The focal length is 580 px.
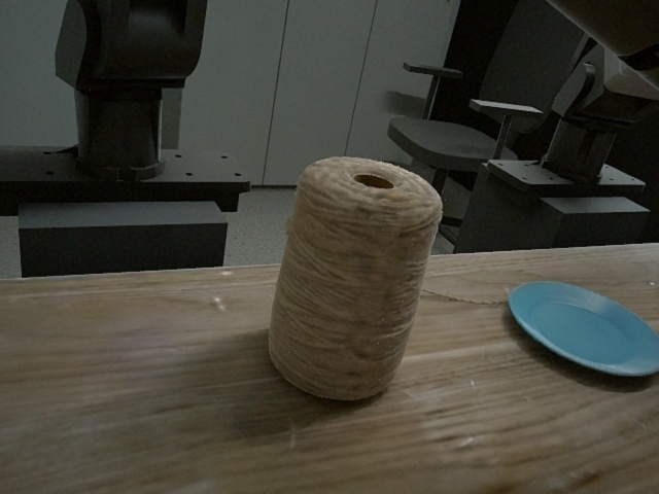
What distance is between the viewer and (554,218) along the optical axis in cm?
61.3

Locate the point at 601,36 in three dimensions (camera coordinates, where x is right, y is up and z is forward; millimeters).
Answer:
(84, 65, 180)

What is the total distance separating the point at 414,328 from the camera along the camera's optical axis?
35.4cm

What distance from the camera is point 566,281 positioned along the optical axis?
453 mm

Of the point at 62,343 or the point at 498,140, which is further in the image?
the point at 498,140

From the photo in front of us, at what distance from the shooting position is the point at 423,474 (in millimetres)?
253

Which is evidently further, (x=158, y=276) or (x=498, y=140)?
(x=498, y=140)

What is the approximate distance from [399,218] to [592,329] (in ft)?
0.702

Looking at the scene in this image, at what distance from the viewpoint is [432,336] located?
351mm

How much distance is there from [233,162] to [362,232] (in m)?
0.288

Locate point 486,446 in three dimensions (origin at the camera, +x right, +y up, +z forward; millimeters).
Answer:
(75, -95, 276)

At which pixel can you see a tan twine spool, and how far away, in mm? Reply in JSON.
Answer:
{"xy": [358, 219], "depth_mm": 240}

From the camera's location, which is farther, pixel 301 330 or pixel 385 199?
pixel 301 330

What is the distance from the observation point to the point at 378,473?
0.249 m

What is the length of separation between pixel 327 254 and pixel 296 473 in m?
0.093

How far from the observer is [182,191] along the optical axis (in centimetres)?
45.2

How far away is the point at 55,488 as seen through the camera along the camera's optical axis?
21.5 cm

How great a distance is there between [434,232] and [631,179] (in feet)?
1.823
